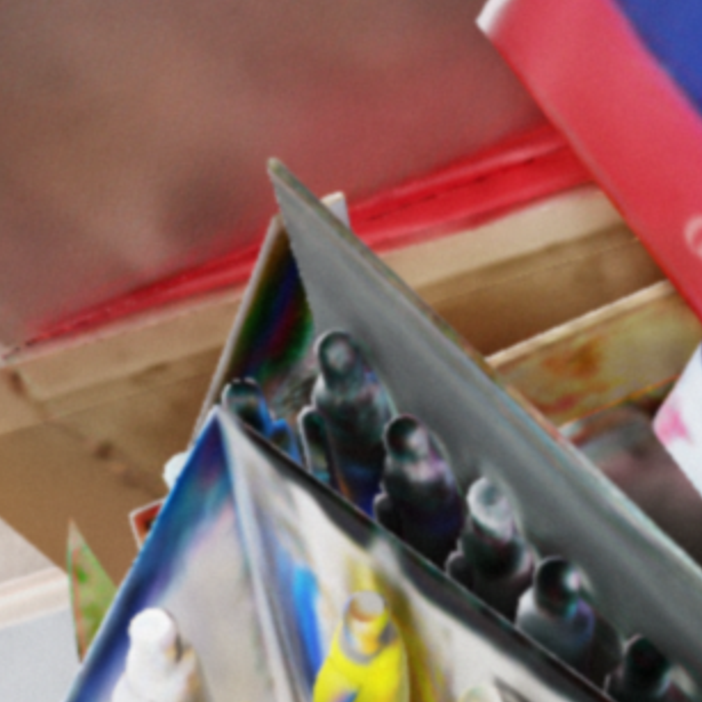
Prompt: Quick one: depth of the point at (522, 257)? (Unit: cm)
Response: 41.2 cm

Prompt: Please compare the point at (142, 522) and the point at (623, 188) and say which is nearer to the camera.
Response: the point at (623, 188)

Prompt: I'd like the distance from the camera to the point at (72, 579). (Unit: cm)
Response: 27.3 cm

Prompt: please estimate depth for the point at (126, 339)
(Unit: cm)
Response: 42.9 cm

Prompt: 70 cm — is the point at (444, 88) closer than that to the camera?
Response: yes

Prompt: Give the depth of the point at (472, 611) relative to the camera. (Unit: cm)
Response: 12.7 cm

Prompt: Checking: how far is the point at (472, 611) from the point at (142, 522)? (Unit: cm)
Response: 18.5 cm

